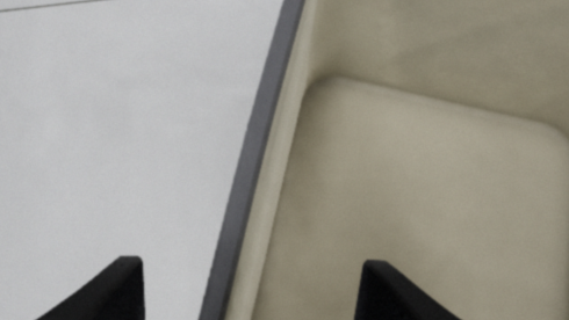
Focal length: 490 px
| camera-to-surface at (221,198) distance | 37 cm |
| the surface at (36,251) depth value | 34 cm |
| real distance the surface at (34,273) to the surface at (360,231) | 24 cm |
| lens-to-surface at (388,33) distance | 35 cm |
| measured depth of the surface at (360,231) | 36 cm |
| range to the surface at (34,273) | 33 cm |
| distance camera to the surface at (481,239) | 37 cm |
